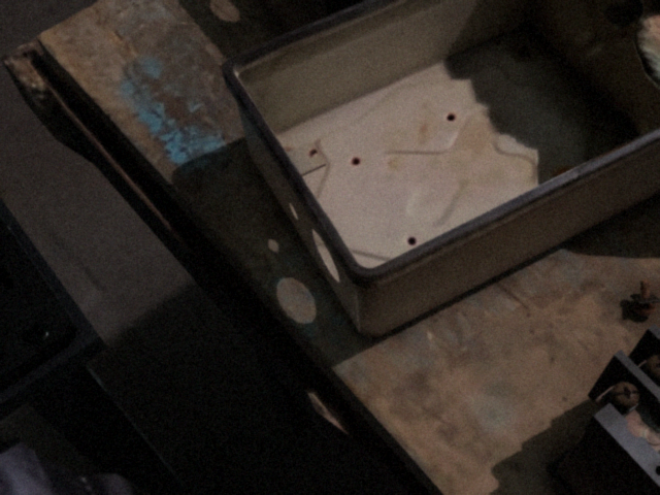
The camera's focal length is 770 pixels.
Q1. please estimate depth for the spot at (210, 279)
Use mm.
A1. 391 mm.

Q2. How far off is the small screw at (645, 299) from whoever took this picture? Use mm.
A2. 339 mm.

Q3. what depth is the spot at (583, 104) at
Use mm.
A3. 406 mm.

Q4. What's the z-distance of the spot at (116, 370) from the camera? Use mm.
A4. 1082 mm.

